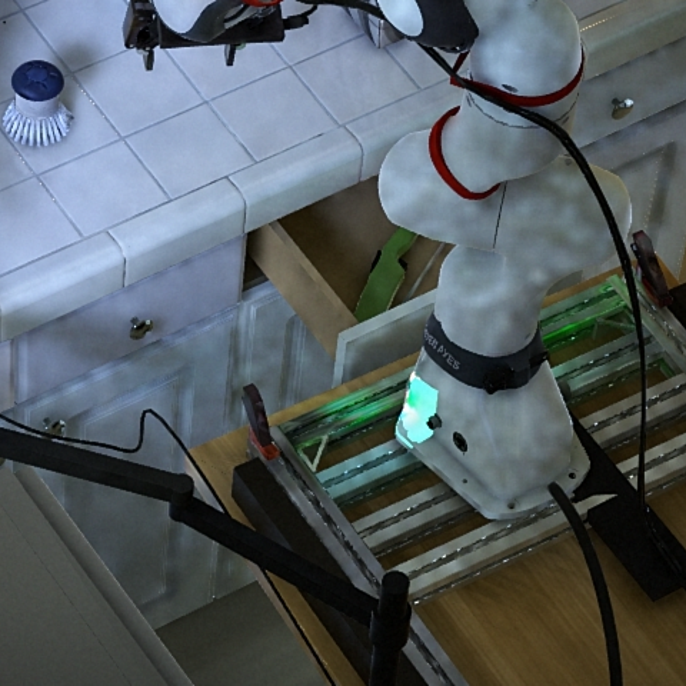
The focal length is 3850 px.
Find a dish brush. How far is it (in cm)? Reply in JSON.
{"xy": [47, 110], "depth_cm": 429.1}
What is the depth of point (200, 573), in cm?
485.5
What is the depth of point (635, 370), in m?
4.255
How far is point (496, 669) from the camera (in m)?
4.008
